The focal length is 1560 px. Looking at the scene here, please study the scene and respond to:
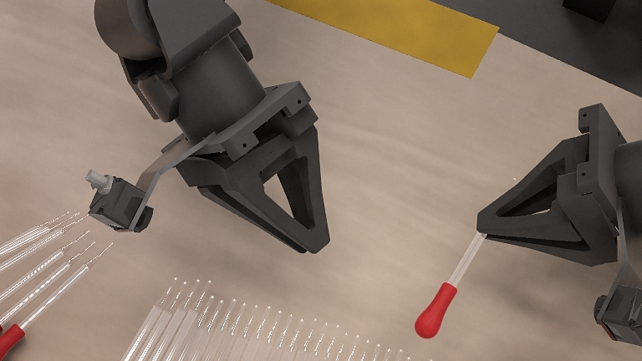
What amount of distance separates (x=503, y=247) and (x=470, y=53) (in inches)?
5.99

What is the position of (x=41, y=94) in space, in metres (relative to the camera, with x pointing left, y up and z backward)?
(0.198, 0.061, -1.104)

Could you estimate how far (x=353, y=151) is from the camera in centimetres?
108.6

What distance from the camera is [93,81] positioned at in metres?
1.108

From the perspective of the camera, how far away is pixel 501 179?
3.536 feet

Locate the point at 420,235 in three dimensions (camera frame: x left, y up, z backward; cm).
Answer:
(-6.8, -3.7, -106.0)

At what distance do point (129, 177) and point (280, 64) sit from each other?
13.7cm

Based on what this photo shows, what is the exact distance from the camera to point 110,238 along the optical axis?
1057 millimetres

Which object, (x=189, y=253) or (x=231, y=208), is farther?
(x=189, y=253)

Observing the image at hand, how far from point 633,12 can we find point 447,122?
674 mm

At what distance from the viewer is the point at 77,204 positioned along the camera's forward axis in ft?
3.504

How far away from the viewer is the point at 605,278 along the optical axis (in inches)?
41.23

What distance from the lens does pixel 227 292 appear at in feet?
3.416

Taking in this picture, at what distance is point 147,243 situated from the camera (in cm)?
105.6

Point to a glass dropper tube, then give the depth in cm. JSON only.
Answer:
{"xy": [152, 336], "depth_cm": 102.0}

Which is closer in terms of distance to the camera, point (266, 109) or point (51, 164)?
point (266, 109)

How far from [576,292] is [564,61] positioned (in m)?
0.673

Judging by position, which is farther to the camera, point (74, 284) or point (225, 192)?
point (74, 284)
